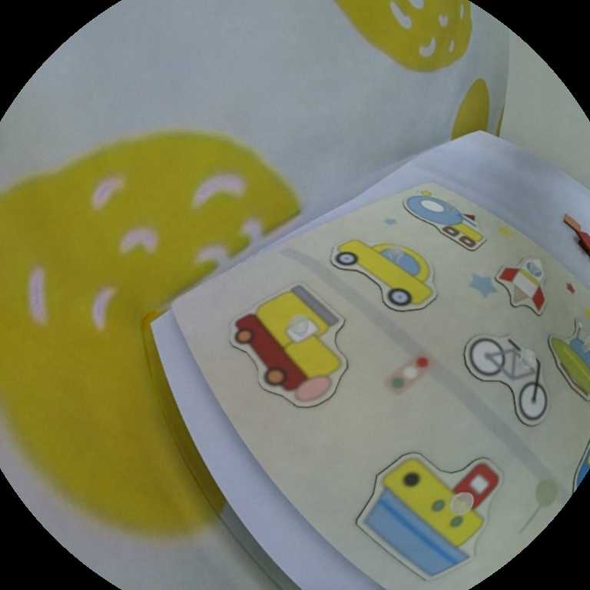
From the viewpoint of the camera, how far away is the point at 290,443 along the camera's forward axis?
0.267ft

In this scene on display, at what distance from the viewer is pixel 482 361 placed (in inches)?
3.18

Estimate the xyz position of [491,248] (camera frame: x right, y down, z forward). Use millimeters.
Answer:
(131, -31, 117)

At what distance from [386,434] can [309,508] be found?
0.04 m

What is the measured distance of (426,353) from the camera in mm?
92

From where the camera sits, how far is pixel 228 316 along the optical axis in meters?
0.12

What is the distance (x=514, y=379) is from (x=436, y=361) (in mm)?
44

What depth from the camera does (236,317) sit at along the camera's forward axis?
0.12m

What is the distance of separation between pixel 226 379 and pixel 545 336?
0.17m

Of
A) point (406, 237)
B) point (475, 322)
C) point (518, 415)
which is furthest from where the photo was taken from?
point (406, 237)

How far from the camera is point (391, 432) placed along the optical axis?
0.08m

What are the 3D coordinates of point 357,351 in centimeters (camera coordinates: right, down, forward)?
(2.8, 2.5, 10.0)

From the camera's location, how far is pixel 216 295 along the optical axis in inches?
5.39

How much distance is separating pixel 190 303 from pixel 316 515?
132 mm

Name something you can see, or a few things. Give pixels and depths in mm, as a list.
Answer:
- wooden vehicle puzzle board (392, 359): 94 mm

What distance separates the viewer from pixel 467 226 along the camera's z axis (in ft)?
0.43

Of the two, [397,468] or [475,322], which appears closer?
[397,468]

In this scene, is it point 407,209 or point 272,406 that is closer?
point 272,406
